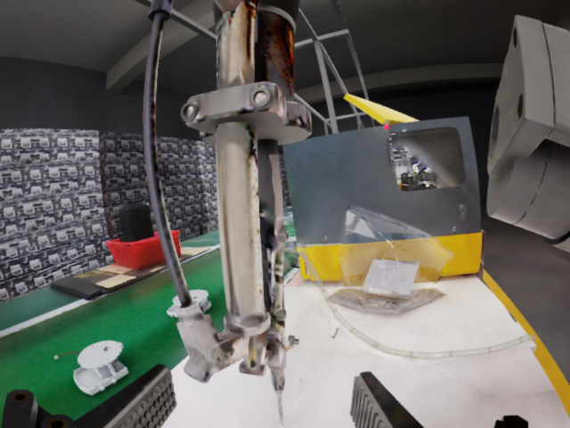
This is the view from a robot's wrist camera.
Give the distance from the end effector fingertips to the white housing at x=104, y=352. Reply in plain English.
=> The white housing at x=104, y=352 is 25.6 cm away.
lateral offset of the translucent hose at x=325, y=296 from the gripper fingers? Reply in plain English.
=> Roughly 6.7 cm right.
Aligning with the clear plastic bag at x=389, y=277. Lateral correction? Vertical correction? Reply in plain English.
=> You'd go 15.4 cm right and 2.1 cm up.
